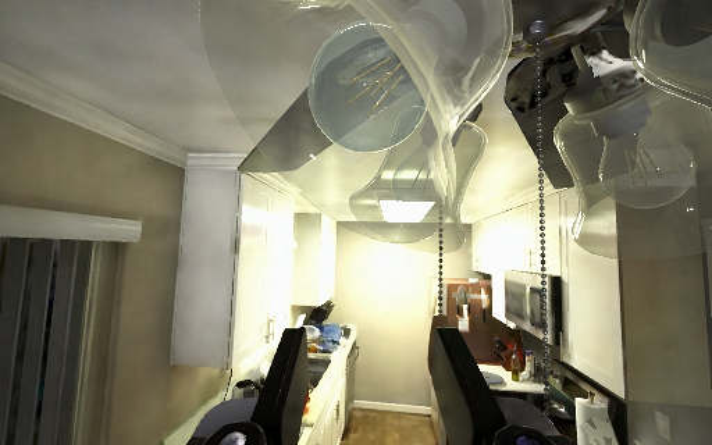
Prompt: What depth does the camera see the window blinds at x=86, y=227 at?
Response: I'd say 105.5 cm.

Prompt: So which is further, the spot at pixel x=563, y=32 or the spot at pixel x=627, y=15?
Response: I'd go with the spot at pixel x=563, y=32.

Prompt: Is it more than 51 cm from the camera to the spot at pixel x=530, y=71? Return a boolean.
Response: False

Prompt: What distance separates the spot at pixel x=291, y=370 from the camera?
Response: Its depth is about 7.9 cm.

